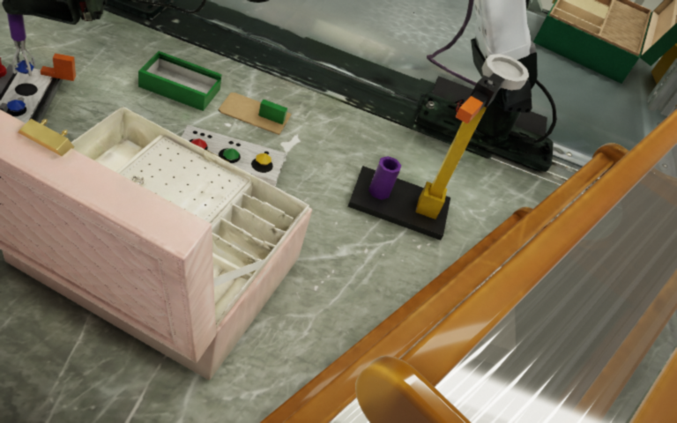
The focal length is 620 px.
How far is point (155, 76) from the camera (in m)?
0.784
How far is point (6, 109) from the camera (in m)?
0.669
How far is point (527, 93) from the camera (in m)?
0.795
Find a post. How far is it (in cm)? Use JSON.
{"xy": [464, 136], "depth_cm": 66.6}
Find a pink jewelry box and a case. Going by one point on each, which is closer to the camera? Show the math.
Pink jewelry box: pixel (51, 210), depth ≈ 38.5 cm
Case: pixel (152, 76), depth ≈ 78.2 cm
Comparison: 38.5 < 78.2
Closer: pink jewelry box
